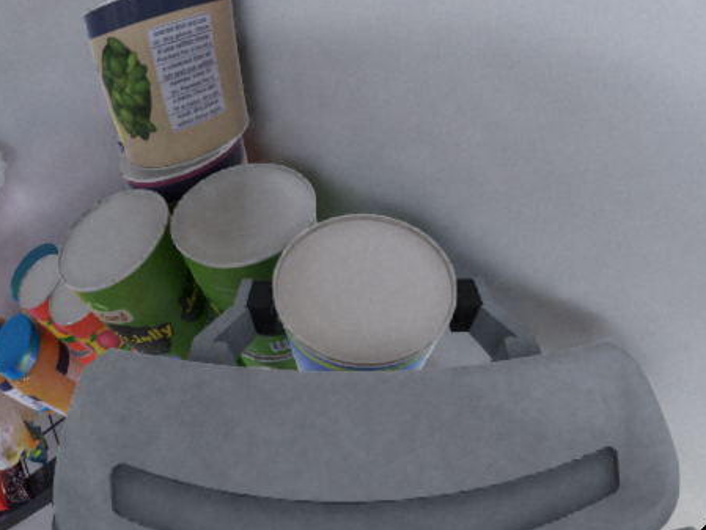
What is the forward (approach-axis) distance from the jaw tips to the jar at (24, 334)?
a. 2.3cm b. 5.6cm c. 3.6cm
a
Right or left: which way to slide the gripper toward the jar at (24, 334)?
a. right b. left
b
